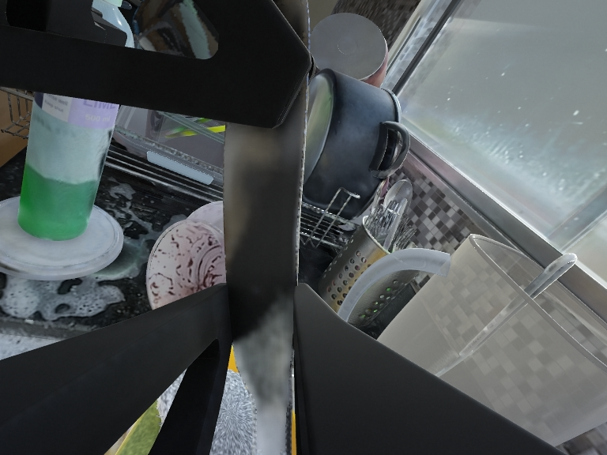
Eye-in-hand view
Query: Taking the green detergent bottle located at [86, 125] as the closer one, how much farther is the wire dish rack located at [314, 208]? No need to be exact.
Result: approximately 24 cm
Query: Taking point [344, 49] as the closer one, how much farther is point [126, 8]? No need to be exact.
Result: approximately 14 cm
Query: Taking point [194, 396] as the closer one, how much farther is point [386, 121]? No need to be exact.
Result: approximately 41 cm
